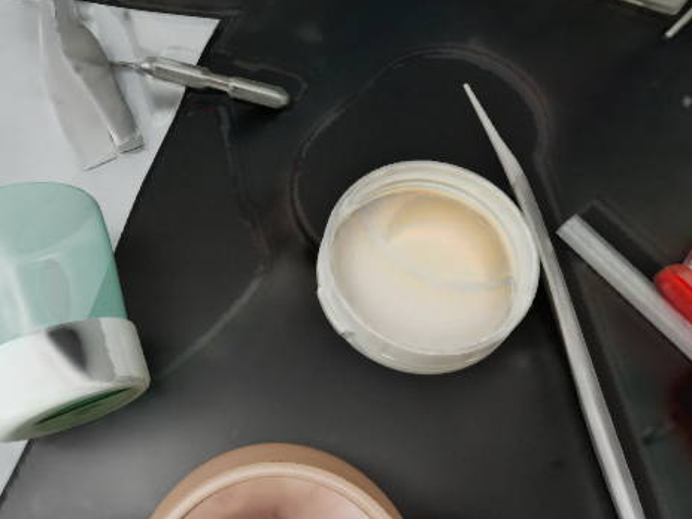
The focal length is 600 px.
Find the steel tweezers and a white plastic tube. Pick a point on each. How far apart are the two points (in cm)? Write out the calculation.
Steel tweezers: at (85, 84), depth ≈ 19.3 cm
White plastic tube: at (661, 313), depth ≈ 16.3 cm
Offset in the image plane ≈ 17.9 cm
Depth offset = 19.3 - 16.3 = 3.0 cm
Total distance = sqrt(offset in the image plane^2 + depth offset^2) = sqrt(17.9^2 + 3.0^2) = 18.1 cm
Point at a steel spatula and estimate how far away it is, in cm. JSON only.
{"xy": [604, 443], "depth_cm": 15.1}
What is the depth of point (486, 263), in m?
0.173
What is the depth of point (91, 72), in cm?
19.4
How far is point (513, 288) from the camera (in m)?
0.168
